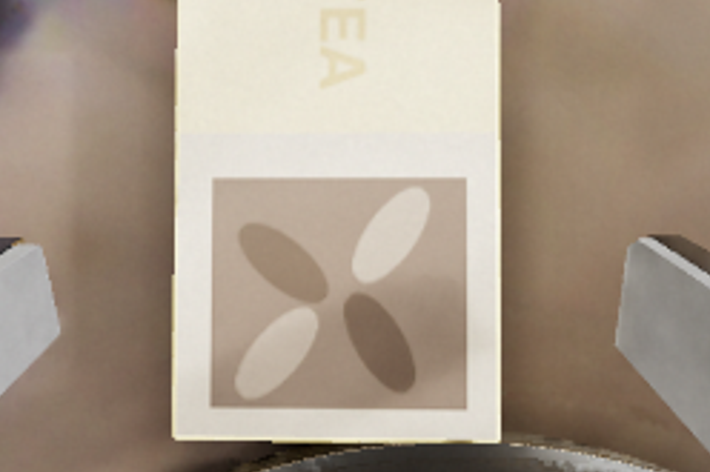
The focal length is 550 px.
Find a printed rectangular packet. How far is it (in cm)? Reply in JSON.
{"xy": [390, 110], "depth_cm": 9.7}
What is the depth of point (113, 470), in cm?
11.8
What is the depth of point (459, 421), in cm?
9.5
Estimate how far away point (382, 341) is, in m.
0.096
